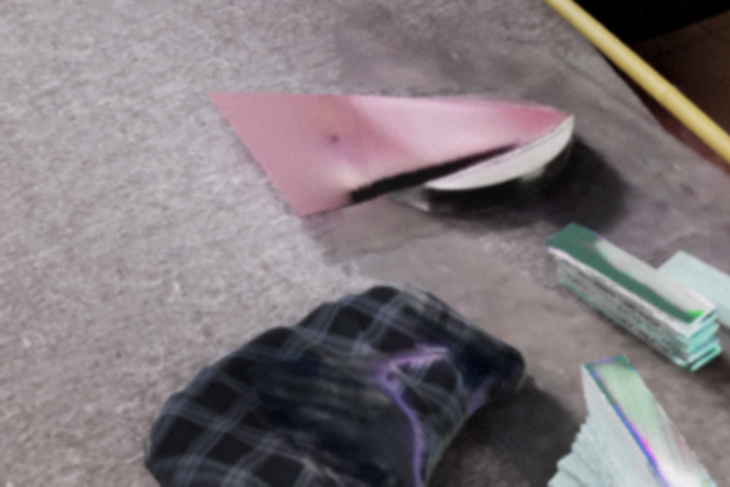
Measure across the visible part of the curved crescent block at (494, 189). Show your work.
True span ~ 3.3 cm
Edge pixels: (483, 162), (502, 205)
Span in pixels = sqrt((502 - 483)**2 + (205 - 162)**2) = 47 px
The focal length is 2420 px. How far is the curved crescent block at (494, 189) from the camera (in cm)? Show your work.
Depth = focal length * true span / span in pixels = 2420 * 3.3 / 47 = 169.9 cm
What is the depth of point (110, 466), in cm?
143.0
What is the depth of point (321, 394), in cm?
145.4
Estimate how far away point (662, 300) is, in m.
1.550
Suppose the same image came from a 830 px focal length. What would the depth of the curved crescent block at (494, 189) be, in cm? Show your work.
Depth = focal length * true span / span in pixels = 830 * 3.3 / 47 = 58.3 cm
